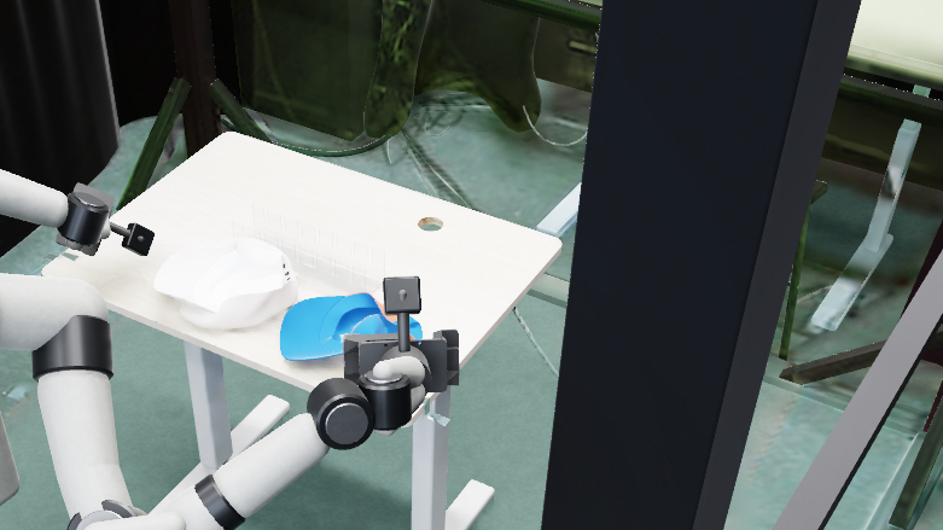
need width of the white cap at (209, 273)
Probably around 21 cm.

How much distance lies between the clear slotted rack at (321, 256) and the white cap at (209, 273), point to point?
Best guess: 21 cm.

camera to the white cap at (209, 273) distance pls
I'd say 238 cm.

